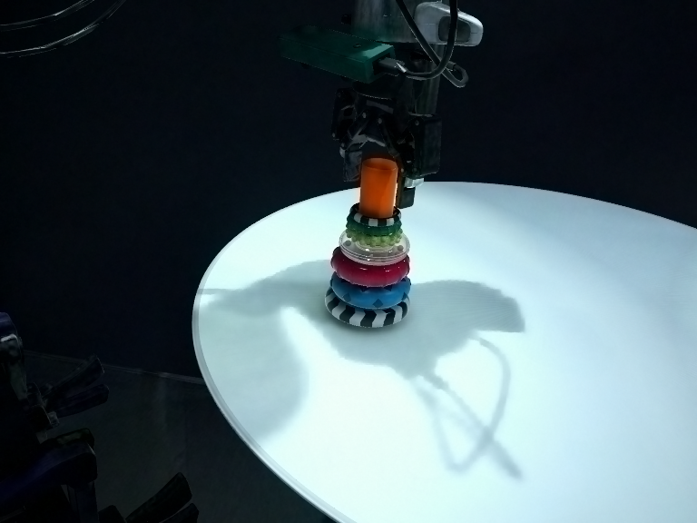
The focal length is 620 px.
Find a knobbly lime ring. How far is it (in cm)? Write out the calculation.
Position in the image: (381, 241)
Edge pixels: (346, 234), (400, 238)
Size in pixels = √((400 − 346)² + (238 − 234)²) = 54 px
True size ≈ 6.3 cm
Depth = focal length × true size ÷ size in pixels = 620 × 6.3 ÷ 54 = 72.3 cm
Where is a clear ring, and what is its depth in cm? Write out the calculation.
Position in the image: (363, 254)
Edge pixels: (339, 246), (409, 249)
Size in pixels = √((409 − 339)² + (249 − 246)²) = 70 px
True size ≈ 8.1 cm
Depth = focal length × true size ÷ size in pixels = 620 × 8.1 ÷ 70 = 71.7 cm
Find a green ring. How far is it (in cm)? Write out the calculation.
Position in the image: (364, 231)
Edge pixels: (346, 222), (399, 230)
Size in pixels = √((399 − 346)² + (230 − 222)²) = 54 px
True size ≈ 6.1 cm
Depth = focal length × true size ÷ size in pixels = 620 × 6.1 ÷ 54 = 70.0 cm
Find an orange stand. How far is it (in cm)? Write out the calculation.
Position in the image: (382, 199)
Edge pixels: (374, 217), (381, 158)
Size in pixels = √((381 − 374)² + (217 − 158)²) = 59 px
True size ≈ 6.8 cm
Depth = focal length × true size ÷ size in pixels = 620 × 6.8 ÷ 59 = 71.5 cm
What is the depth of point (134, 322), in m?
2.224
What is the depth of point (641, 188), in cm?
172.3
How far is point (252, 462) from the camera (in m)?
1.967
